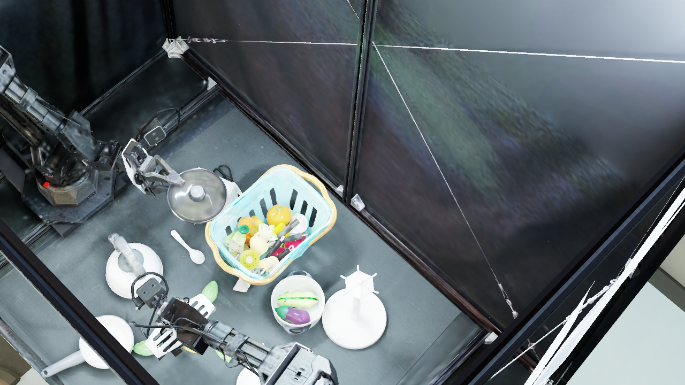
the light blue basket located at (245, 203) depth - 2.32 meters
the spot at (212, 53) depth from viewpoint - 2.51 meters
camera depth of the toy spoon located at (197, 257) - 2.36 meters
